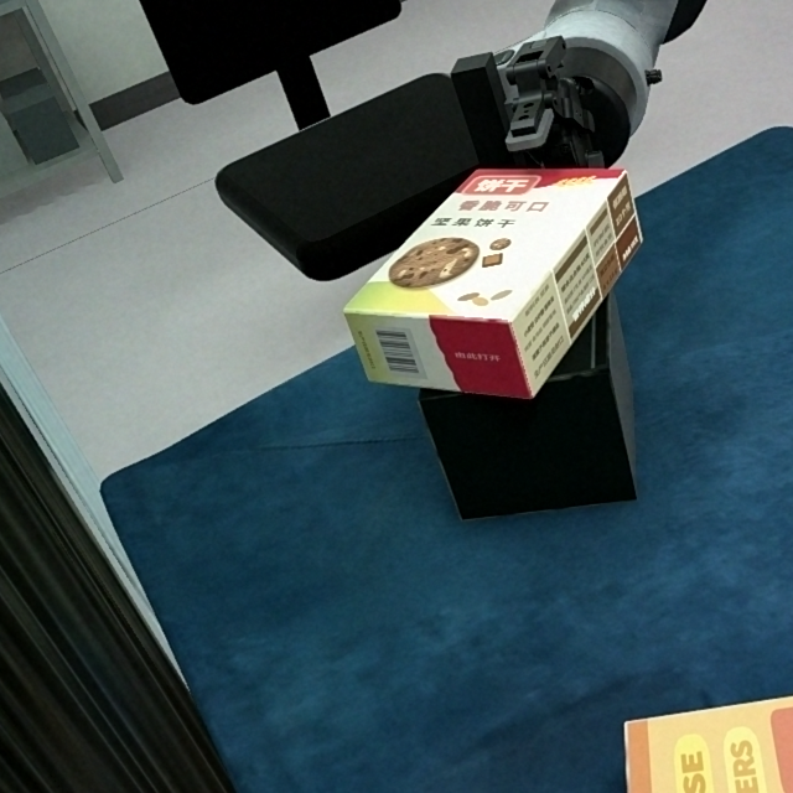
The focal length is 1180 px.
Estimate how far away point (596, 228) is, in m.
0.62
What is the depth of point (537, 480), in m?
0.64
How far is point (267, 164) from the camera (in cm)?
184.2
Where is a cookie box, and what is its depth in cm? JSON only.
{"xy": [533, 294], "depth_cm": 57.2}
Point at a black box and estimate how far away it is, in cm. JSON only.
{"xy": [592, 457], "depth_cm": 62.2}
